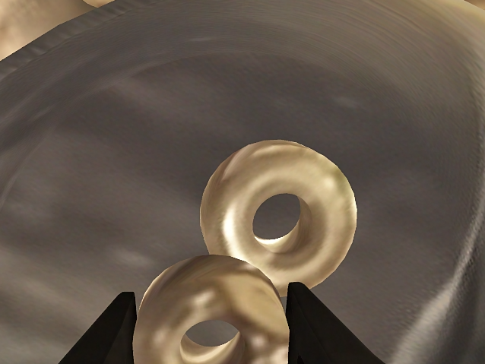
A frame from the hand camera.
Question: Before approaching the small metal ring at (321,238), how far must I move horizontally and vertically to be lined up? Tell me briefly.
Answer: Correction is 1.1 in to the right and 0.1 in up.

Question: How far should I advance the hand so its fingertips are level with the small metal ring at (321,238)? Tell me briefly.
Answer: That'd be 0.8 in.

